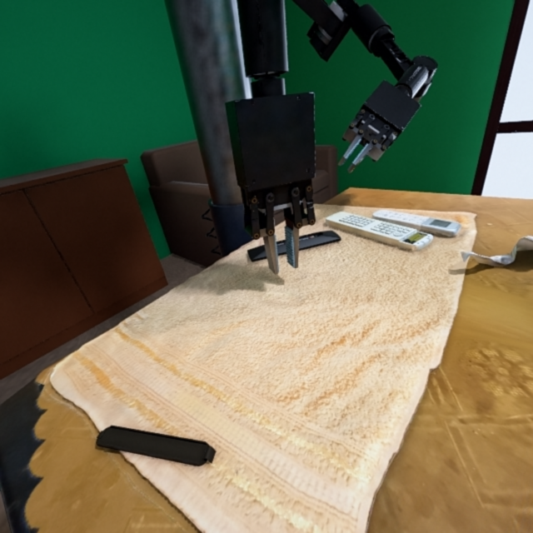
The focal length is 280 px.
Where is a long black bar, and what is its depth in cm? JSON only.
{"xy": [184, 447], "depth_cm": 24.0}
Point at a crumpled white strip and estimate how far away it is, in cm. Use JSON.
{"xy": [497, 261], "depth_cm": 40.0}
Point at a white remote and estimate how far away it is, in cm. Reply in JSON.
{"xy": [343, 220], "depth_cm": 58.5}
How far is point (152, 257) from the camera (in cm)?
188.9
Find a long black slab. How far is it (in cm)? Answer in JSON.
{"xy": [321, 241], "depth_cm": 53.0}
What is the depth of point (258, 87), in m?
0.295
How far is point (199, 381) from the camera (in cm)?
30.2
